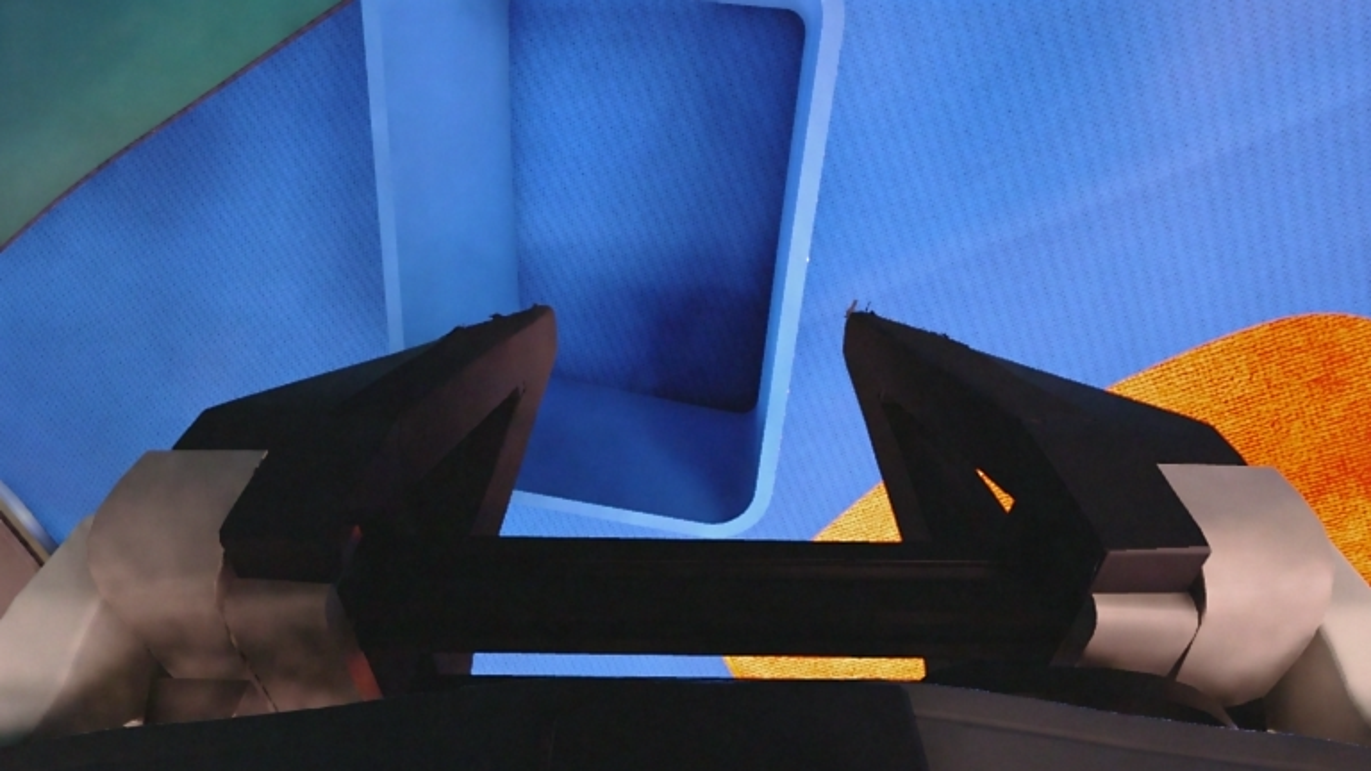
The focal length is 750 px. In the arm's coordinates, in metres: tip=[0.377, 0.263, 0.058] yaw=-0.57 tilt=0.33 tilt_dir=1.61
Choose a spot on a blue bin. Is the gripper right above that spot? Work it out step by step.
Blue bin: pixel (663, 459)
Going straight down, the gripper lands at: (759, 222)
Error right in the image ~ -0.026 m
Error up in the image ~ -0.080 m
Image right, in the arm's axes = (cos(yaw), sin(yaw)) = (cos(-0.57), sin(-0.57)) = (0.842, -0.540)
Image up, in the arm's axes = (-sin(yaw), cos(yaw)) = (0.540, 0.842)
Move = error right * image right + error up * image up = -0.026 * (0.842, -0.540) + (-0.080) * (0.540, 0.842) = (-0.065, -0.053) m
New position = tip + move = (0.377, 0.263) + (-0.065, -0.053) = (0.312, 0.210) m
Distance to move = sqrt((-0.065)**2 + (-0.053)**2) = 0.084 m
Lined up (within 0.02 m)? 0.084 >= 0.02, so no
